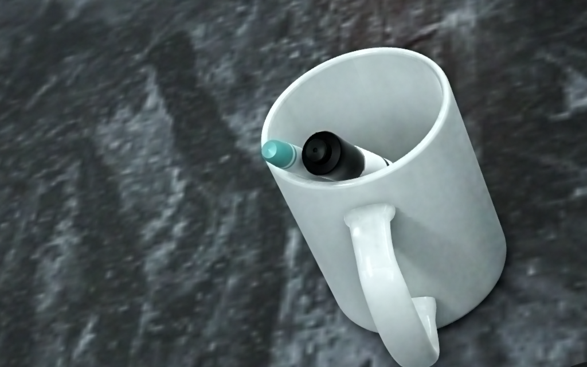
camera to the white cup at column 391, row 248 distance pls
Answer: 693 mm.
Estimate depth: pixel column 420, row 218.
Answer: 720 mm.
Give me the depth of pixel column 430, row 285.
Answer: 744 mm.
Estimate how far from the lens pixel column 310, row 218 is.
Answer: 728 mm.
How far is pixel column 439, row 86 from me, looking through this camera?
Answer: 734 mm.
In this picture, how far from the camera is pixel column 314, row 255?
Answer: 760 mm.
